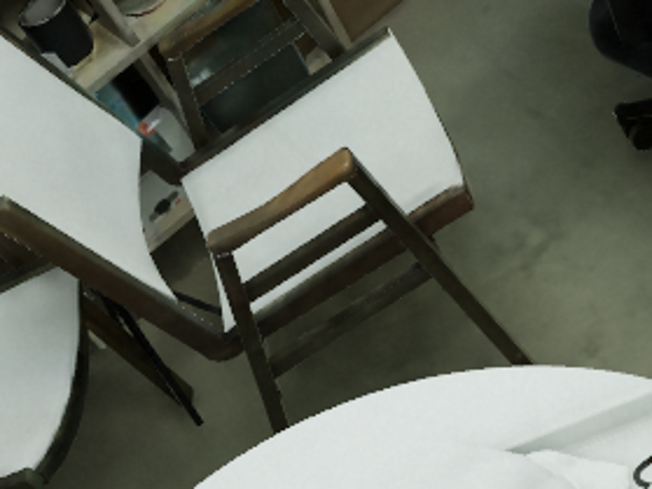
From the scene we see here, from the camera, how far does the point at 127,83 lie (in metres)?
2.685

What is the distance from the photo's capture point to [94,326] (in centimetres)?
243.1

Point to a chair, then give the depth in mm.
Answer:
(375, 188), 1896 mm

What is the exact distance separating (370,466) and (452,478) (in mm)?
142

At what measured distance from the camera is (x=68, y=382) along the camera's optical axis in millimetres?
2135

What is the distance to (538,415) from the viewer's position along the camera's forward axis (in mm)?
1313

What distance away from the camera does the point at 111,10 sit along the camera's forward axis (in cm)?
252.7

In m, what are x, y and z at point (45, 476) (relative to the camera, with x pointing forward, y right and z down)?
(1.997, -0.391, 0.325)

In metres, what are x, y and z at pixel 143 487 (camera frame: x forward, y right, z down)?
(2.508, -0.322, 0.432)

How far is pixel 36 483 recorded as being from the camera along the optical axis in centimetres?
197.9

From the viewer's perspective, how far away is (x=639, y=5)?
2.008m

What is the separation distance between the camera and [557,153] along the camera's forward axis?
2.638m
